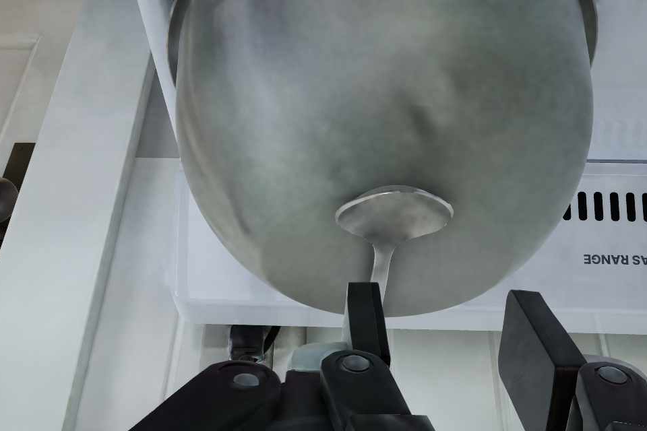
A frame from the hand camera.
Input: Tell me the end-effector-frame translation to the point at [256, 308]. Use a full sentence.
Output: It's 71 mm to the left, 133 mm down and 296 mm forward in the gripper's frame.
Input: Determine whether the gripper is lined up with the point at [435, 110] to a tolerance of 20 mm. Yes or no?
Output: no
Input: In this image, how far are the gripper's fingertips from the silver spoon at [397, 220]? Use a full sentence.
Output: The Euclidean distance from the gripper fingertips to the silver spoon at [397, 220] is 111 mm.
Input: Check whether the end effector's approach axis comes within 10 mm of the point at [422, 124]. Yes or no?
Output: no
